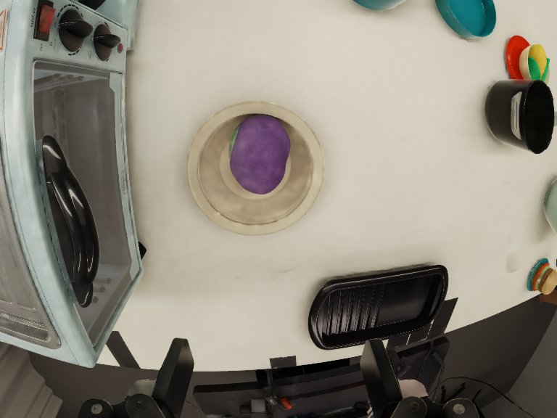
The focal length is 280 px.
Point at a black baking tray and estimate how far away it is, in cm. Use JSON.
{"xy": [349, 312], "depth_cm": 44.1}
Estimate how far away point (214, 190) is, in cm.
33.7
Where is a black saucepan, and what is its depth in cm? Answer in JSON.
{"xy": [529, 102], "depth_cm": 31.1}
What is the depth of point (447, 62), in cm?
31.2
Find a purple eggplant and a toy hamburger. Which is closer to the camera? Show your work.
Purple eggplant: at (263, 136), depth ≈ 26.8 cm
Toy hamburger: at (539, 282), depth ≈ 45.9 cm
Comparison: 26.8 < 45.9
Answer: purple eggplant
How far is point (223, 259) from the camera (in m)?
0.39
